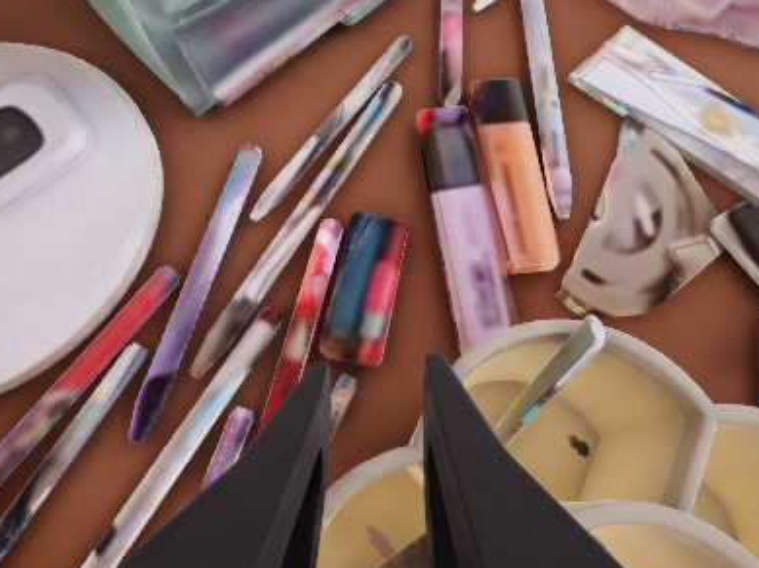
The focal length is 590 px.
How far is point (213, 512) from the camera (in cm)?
6.5
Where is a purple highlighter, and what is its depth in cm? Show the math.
Location: (447, 131)
Opposite edges: (437, 233), (493, 222)
Size in pixels = √((493 - 437)² + (233 - 222)²) = 57 px
Real size ≈ 2.4 cm
Depth = focal length · real size / size in pixels = 590 · 2.4 / 57 = 24.8 cm
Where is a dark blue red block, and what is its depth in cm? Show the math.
Location: (369, 313)
Opposite edges: (348, 363), (378, 214)
Size in pixels = √((378 - 348)² + (363 - 214)²) = 152 px
Real size ≈ 6.3 cm
Depth = focal length · real size / size in pixels = 590 · 6.3 / 152 = 24.5 cm
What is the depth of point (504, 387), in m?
0.229
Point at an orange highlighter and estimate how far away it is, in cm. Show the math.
Location: (518, 221)
Opposite edges: (486, 181), (540, 169)
Size in pixels = √((540 - 486)² + (181 - 169)²) = 55 px
Real size ≈ 2.5 cm
Depth = focal length · real size / size in pixels = 590 · 2.5 / 55 = 26.8 cm
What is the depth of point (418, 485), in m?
0.214
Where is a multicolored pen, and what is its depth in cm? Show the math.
Location: (340, 162)
Opposite edges: (193, 376), (396, 82)
Size in pixels = √((396 - 193)² + (376 - 82)²) = 357 px
Real size ≈ 15.9 cm
Depth = focal length · real size / size in pixels = 590 · 15.9 / 357 = 26.3 cm
